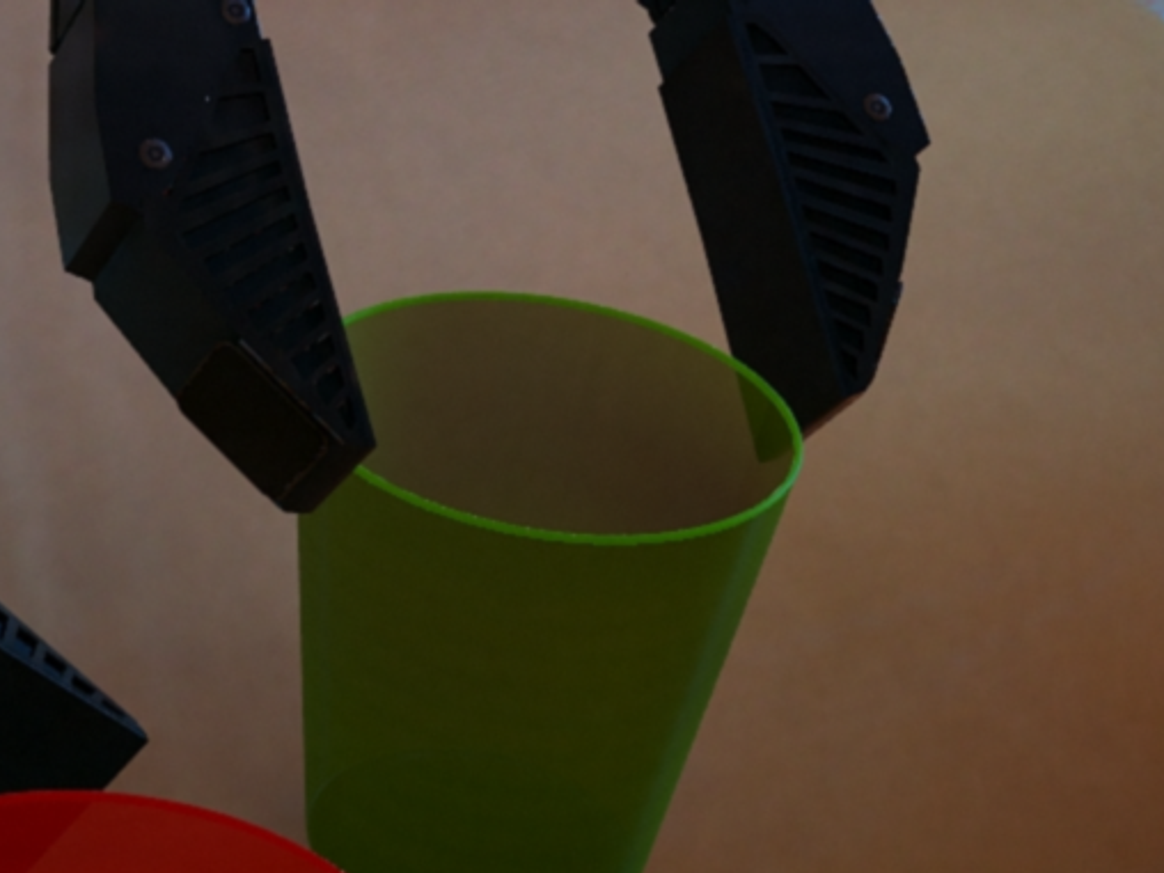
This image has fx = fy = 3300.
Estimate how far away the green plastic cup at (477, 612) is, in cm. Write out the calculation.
Real span ≈ 6.5 cm
Edges: (297, 572), (721, 666)
Span in pixels = sqrt((721 - 297)^2 + (666 - 572)^2) = 434 px
Depth = focal length * real span / span in pixels = 3300 * 6.5 / 434 = 49.4 cm
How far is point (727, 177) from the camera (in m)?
0.51
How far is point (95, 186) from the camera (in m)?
0.47
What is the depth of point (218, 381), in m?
0.47
